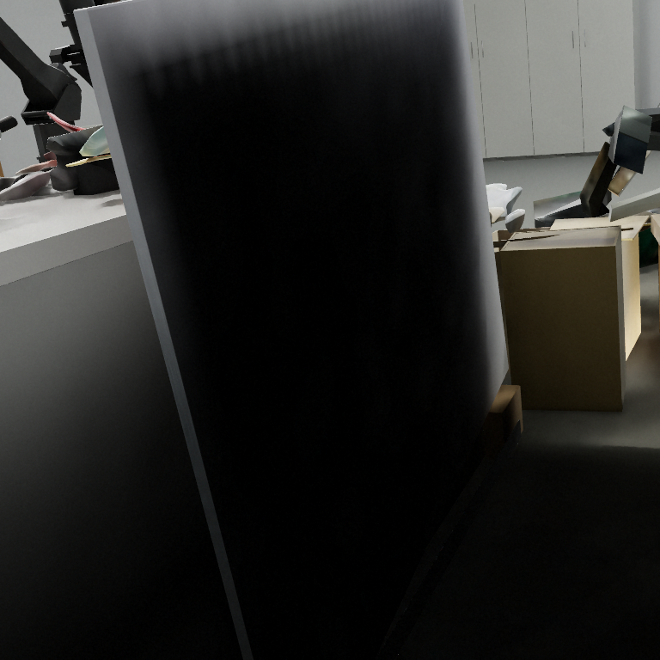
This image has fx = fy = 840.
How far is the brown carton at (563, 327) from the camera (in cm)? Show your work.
Real size ≈ 50.5 cm
Edges: (560, 229), (566, 410)
Size in pixels = √((566 − 560)² + (410 − 229)²) = 181 px
Distance from the camera = focal length × real size / size in pixels = 840 × 50.5 / 181 = 234.4 cm
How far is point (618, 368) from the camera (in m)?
2.258
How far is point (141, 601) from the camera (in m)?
0.936
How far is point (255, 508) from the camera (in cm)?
102.9
